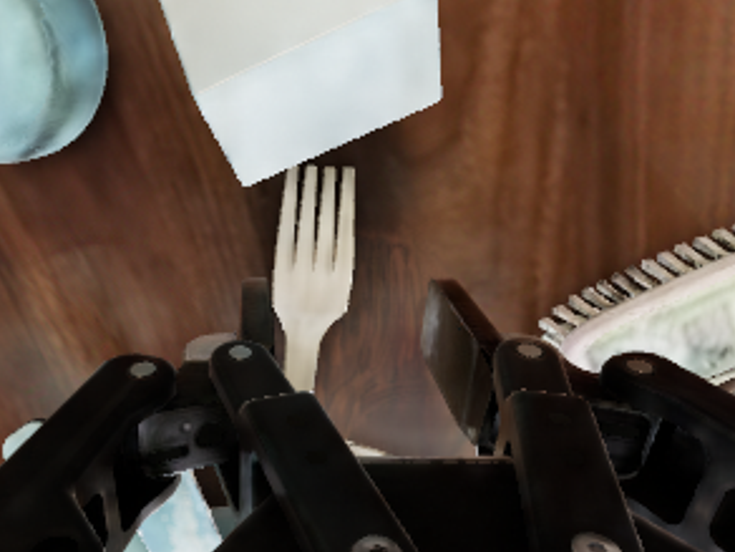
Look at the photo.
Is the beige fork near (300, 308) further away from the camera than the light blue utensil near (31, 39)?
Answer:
yes
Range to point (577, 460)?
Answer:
9.4 cm
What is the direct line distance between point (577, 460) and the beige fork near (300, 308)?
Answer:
13.6 cm
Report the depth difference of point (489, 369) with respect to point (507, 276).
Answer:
-11.3 cm
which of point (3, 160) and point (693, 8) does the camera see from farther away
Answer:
point (693, 8)
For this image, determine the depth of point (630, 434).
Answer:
12.9 cm
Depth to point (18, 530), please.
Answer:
7.4 cm
